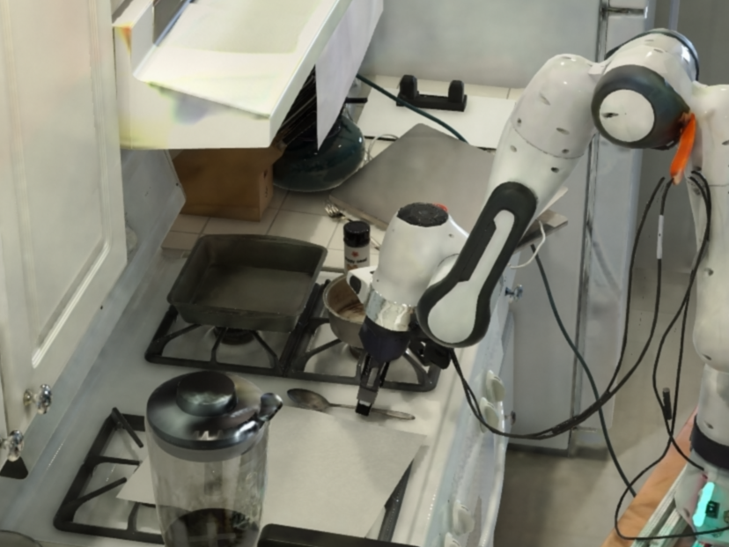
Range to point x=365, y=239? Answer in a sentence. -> Measured from the camera, point x=365, y=239 is 9.4 feet away.
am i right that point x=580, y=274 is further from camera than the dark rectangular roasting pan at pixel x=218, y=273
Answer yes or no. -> yes
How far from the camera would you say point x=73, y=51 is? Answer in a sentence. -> The distance from the camera to point x=73, y=51 comes out to 5.9 feet.
